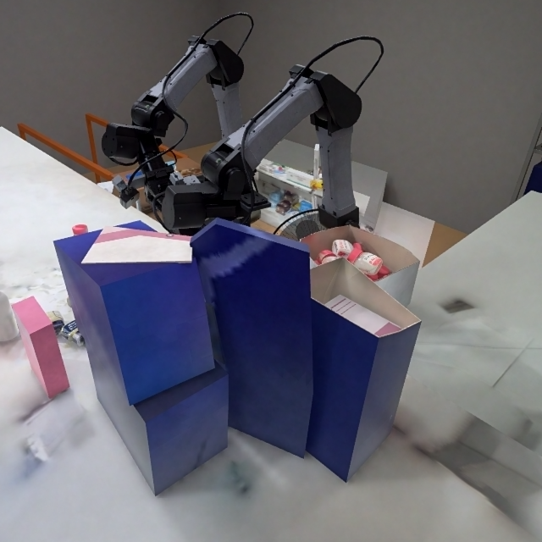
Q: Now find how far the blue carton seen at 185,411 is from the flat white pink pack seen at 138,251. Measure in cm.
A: Around 20.7 centimetres
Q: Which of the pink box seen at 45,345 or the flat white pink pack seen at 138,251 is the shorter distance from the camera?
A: The flat white pink pack
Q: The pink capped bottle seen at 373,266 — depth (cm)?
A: Around 75.1 centimetres
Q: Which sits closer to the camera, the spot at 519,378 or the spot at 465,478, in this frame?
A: The spot at 465,478
